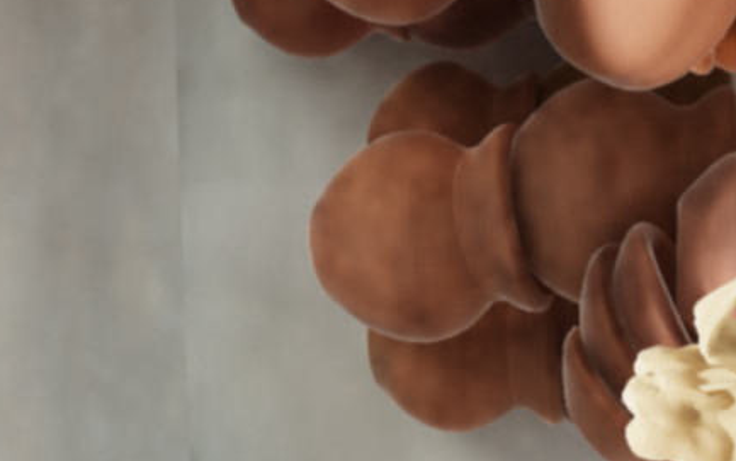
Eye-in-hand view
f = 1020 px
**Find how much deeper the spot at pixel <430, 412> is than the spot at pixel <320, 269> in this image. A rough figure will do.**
6 centimeters

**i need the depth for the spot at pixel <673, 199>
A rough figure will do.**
36 centimeters

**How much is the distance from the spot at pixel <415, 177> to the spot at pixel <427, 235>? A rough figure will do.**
2 centimeters

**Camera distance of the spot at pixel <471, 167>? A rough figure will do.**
39 centimeters

